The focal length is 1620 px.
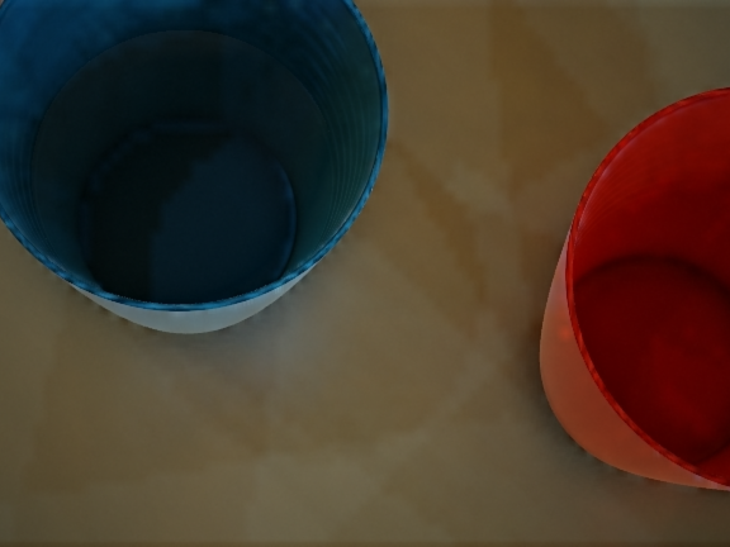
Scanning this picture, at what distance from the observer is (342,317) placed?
0.377 meters

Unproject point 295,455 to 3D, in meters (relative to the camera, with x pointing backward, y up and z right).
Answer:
(-0.369, -0.042, -0.016)

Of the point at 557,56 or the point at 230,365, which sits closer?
the point at 230,365

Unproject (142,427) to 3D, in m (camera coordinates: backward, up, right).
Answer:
(-0.367, -0.035, -0.051)

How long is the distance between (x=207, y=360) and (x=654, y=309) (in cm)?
10.5

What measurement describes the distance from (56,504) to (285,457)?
5.3 cm

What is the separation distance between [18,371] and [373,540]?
9.0cm

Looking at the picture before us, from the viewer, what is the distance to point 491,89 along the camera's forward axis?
39.3 centimetres

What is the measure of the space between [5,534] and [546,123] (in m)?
0.160

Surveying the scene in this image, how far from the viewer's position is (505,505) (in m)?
0.371

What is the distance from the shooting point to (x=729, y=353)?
1.246 feet

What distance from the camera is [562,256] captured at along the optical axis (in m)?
0.308

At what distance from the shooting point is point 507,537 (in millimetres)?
369

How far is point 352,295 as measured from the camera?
1.241ft

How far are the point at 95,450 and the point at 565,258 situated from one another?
12.8cm

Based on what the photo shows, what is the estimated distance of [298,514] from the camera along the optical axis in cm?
36.6

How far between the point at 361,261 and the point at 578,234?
6.5 cm

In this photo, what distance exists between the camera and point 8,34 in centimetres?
30.1

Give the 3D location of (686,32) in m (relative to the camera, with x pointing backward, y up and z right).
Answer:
(-0.400, 0.059, 0.079)

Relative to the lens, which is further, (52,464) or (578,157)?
(578,157)
